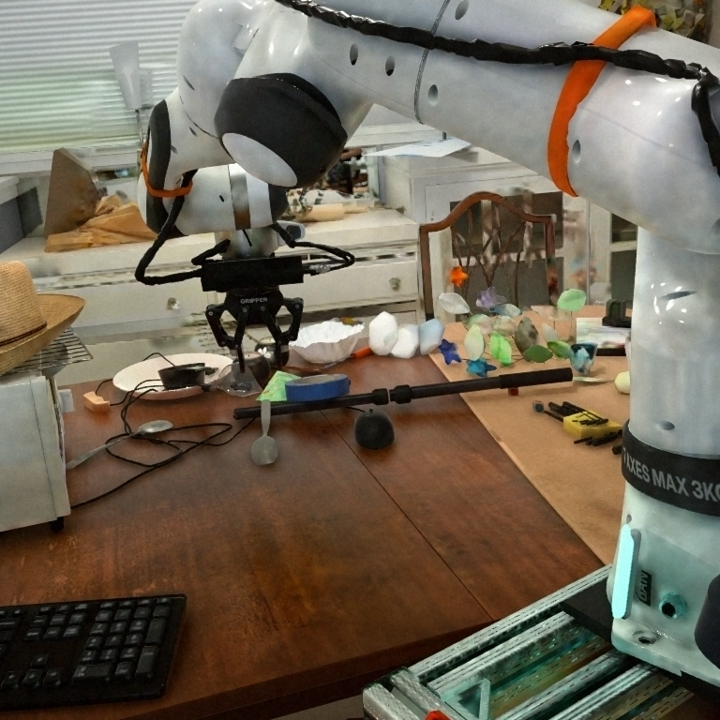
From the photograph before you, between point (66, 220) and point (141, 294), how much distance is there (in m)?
0.363

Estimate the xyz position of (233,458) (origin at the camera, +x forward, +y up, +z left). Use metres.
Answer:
(1.260, -0.145, 0.185)

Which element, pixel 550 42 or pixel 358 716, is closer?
pixel 550 42

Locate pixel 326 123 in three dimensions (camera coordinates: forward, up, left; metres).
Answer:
(0.638, 0.175, 0.025)

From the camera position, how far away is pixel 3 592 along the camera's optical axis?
0.955 meters

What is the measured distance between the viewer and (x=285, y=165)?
66.5 cm

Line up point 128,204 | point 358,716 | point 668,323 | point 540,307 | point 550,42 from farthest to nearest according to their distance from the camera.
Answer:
point 128,204 > point 358,716 > point 540,307 > point 668,323 > point 550,42

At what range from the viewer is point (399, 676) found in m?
0.602

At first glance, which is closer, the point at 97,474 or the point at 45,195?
the point at 97,474

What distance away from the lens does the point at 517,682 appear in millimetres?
624

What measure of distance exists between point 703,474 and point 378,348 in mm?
1126

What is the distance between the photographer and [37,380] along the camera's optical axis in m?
1.021

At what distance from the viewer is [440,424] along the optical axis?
133.1cm

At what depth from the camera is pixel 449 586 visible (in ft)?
2.963

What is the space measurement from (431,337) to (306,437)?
1.438 ft

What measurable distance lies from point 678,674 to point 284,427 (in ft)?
2.822

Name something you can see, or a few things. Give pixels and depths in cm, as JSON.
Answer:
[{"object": "side chair", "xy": [425, 245], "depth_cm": 243.7}, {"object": "white fluted bowl", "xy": [342, 335], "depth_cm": 174.6}, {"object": "black keyboard", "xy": [127, 650], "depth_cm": 80.5}, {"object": "colourful decoration", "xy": [480, 325], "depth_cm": 167.3}, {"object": "silver spoon", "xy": [265, 450], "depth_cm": 124.3}]

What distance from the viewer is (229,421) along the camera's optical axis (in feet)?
4.614
